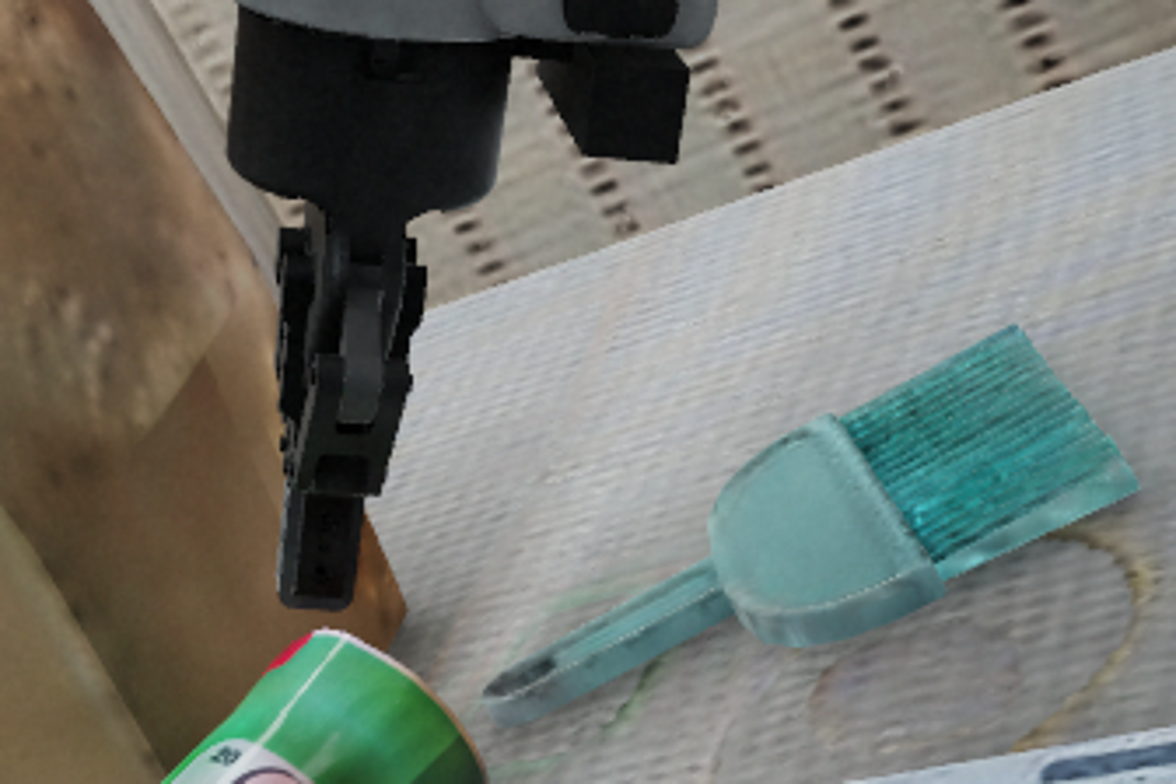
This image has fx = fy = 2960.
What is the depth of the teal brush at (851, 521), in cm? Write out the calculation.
True size ~ 19.3 cm
Endpoints: (483, 706), (1082, 406)
Size in the image = sqrt((1082 - 483)**2 + (706 - 406)**2) = 670 px
Depth = focal length * true size / size in the image = 2960 * 19.3 / 670 = 85.3 cm
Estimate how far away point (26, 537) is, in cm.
81.4
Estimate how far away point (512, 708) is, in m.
0.874
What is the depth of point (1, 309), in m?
0.827
